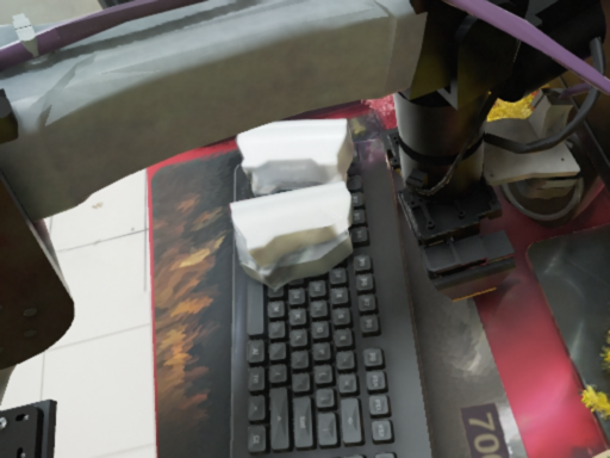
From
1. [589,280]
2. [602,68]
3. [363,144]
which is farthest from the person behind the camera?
[363,144]

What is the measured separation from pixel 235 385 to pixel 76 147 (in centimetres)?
33.2

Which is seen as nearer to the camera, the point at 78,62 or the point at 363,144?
the point at 78,62

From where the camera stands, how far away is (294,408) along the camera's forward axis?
45.9cm

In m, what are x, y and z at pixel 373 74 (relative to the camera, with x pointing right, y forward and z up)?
(0.031, 0.255, 0.070)

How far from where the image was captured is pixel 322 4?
0.231m

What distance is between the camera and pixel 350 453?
44.3cm

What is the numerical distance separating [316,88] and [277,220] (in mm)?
231

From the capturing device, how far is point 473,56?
26.9cm

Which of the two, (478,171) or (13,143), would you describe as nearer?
(13,143)

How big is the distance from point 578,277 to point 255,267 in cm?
27.8

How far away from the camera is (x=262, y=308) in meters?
0.509

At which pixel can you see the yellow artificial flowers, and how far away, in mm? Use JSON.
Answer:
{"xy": [603, 408], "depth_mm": 385}

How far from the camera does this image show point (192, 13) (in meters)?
0.221

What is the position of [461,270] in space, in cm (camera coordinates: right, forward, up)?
(11.4, 40.9, -3.0)

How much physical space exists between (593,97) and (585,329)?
0.216m

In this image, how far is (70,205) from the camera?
221mm

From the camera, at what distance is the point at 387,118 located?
529 millimetres
